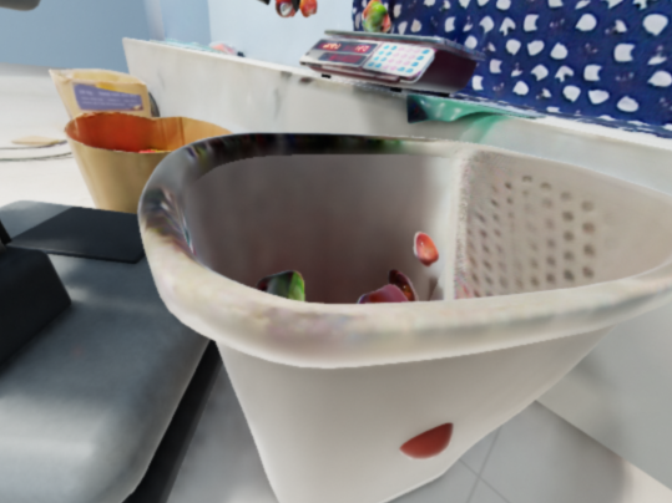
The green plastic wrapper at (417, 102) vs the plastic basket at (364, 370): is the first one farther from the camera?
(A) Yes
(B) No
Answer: (A)
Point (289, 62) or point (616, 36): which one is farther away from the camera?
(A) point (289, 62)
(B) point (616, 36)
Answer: (A)
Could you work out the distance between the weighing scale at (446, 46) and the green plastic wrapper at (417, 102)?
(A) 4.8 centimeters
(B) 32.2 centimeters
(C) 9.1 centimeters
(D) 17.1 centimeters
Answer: (D)
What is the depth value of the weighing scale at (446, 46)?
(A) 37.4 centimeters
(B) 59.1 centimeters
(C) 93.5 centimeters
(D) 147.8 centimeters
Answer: (B)
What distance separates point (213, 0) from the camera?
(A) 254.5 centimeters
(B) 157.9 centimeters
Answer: (B)
